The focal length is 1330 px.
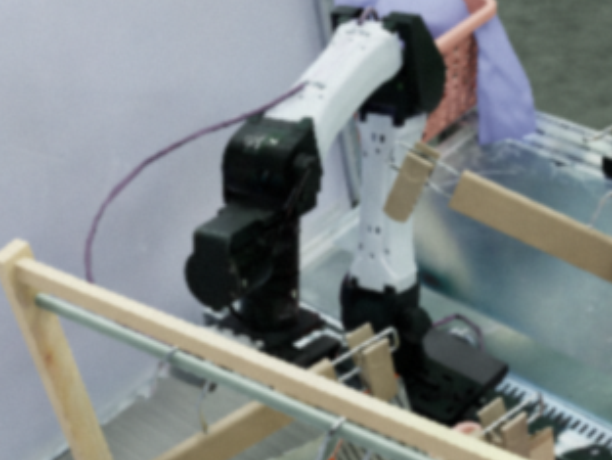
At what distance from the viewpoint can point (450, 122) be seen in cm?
199.0

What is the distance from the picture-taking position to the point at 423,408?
1503 mm

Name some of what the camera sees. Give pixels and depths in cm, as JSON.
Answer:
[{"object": "empty wooden hanger", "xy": [575, 245], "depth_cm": 90.9}]

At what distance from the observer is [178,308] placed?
1713 mm

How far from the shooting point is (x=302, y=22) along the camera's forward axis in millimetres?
1707

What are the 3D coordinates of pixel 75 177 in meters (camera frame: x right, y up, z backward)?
(-0.263, 0.060, -1.520)

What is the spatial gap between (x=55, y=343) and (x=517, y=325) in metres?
0.834

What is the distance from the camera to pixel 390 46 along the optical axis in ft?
4.331

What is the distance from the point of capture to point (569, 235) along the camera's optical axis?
908mm

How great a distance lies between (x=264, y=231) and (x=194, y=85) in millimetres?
457

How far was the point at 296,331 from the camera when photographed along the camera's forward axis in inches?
49.32

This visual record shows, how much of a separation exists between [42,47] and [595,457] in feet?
2.424

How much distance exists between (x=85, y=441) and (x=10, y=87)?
0.572 meters

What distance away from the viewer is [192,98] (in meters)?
1.612

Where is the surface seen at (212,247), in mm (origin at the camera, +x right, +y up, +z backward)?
(-81, -15, -1154)
